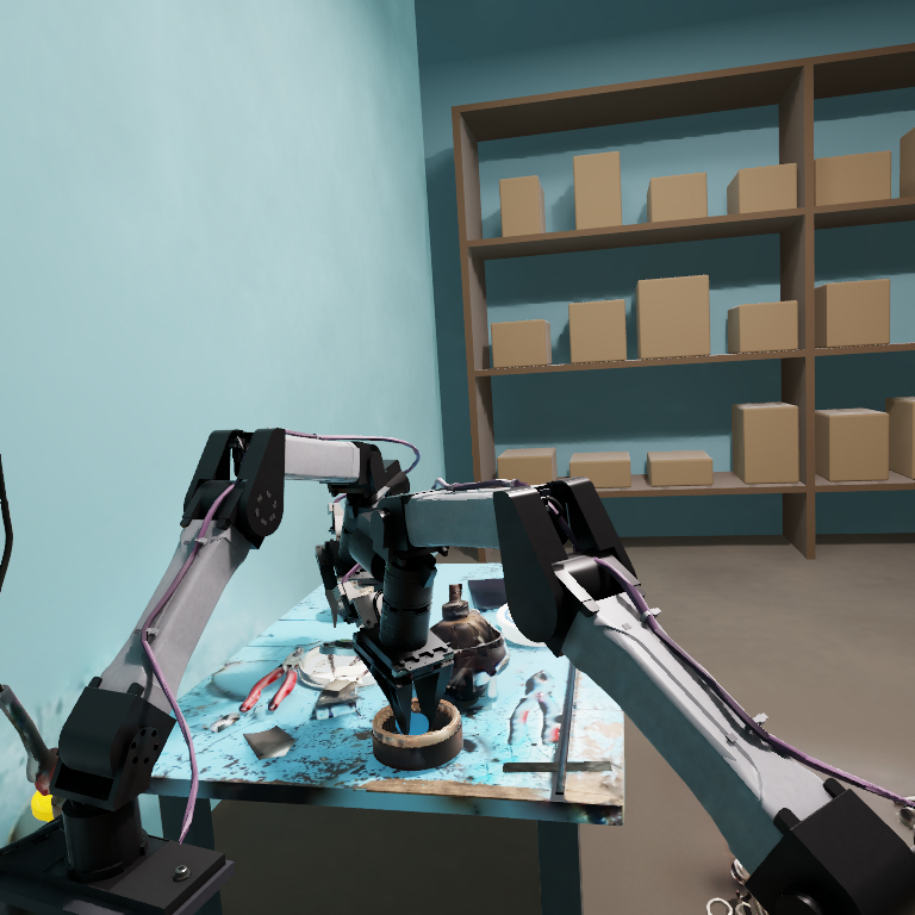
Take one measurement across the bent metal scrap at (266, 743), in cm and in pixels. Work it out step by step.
Actual span: about 5.1 cm
Edges: (250, 747), (293, 737)
Apparent span = sqrt((293 - 250)^2 + (747 - 737)^2) = 44 px
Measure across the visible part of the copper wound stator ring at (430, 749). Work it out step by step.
Actual span: about 10.2 cm
Edges: (373, 741), (462, 731)
Apparent span = sqrt((462 - 373)^2 + (741 - 731)^2) = 90 px
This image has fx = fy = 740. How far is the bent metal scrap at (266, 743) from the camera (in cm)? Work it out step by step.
Depth = focal length * actual span / apparent span = 740 * 5.1 / 44 = 85.8 cm
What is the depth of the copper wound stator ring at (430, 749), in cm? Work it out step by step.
Depth = focal length * actual span / apparent span = 740 * 10.2 / 90 = 83.9 cm
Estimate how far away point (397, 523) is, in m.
0.78
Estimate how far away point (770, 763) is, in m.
0.47
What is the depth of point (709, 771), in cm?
48.5
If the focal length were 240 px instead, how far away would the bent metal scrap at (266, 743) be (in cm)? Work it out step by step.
Depth = focal length * actual span / apparent span = 240 * 5.1 / 44 = 27.8 cm
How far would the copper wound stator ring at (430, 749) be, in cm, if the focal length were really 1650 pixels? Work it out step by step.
Depth = focal length * actual span / apparent span = 1650 * 10.2 / 90 = 187.0 cm
